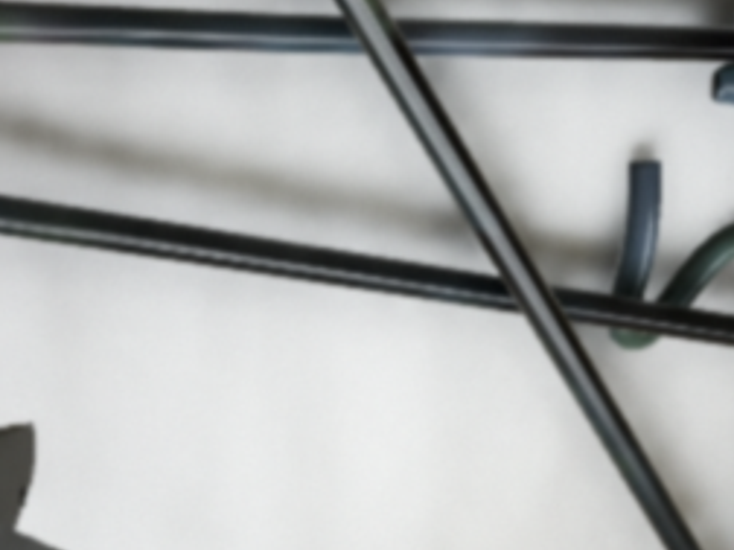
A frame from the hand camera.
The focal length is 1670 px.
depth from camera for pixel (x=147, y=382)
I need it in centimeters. 33.2
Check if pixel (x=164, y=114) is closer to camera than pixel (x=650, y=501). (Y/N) Y
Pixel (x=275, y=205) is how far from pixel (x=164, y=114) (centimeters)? 3.0
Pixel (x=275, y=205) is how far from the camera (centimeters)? 32.9
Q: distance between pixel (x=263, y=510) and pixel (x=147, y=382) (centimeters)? 4.2
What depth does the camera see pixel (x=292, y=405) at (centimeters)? 34.7
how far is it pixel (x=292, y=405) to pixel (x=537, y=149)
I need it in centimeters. 7.3
